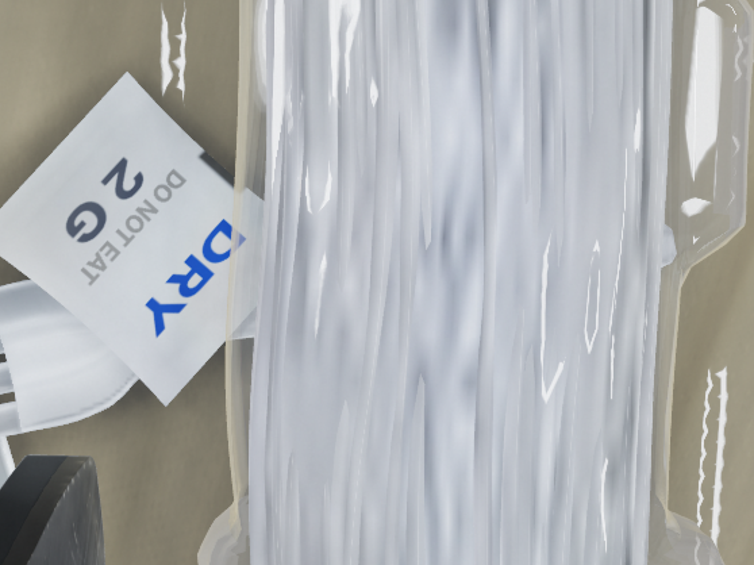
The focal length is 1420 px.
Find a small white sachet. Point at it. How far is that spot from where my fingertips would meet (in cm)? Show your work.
Where the fingertips would meet: pixel (464, 486), depth ≈ 17.9 cm
Small white sachet: pixel (147, 253), depth ≈ 24.9 cm
Ahead = object depth - fingertip depth = 24.9 - 17.9 = 7.0 cm
Right of the fingertips ≈ -5.5 cm
Down from the fingertips ≈ -2.6 cm
Total distance = √(ahead² + right² + down²) = √(7.0² + (-5.5)² + (-2.6)²) = 9.3 cm
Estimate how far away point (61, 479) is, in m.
0.154
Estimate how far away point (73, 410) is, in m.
0.257
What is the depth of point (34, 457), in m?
0.161
